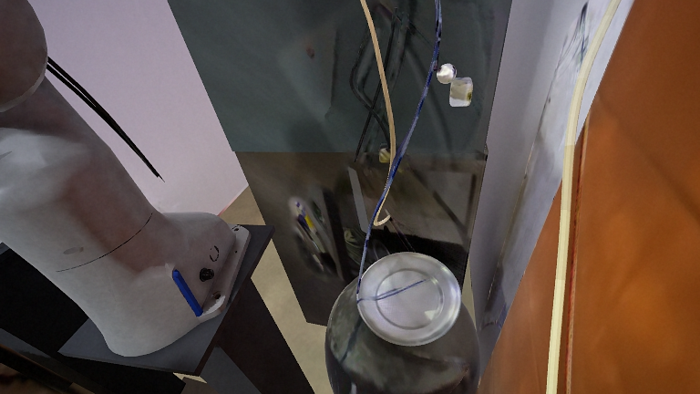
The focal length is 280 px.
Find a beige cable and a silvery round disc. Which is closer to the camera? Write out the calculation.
Beige cable: pixel (571, 120), depth ≈ 22.9 cm
Silvery round disc: pixel (389, 288), depth ≈ 63.1 cm
Compare the depths: 22.9 < 63.1
Closer: beige cable
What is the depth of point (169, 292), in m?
0.317
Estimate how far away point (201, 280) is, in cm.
36.3
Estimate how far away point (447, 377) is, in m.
0.550
